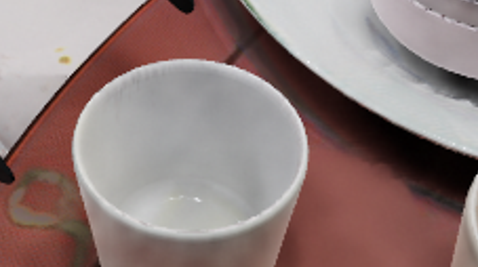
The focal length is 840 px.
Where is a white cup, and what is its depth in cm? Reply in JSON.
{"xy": [175, 169], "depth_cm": 31.8}
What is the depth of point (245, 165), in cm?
30.3
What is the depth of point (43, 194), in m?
0.336
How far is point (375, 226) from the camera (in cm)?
31.9
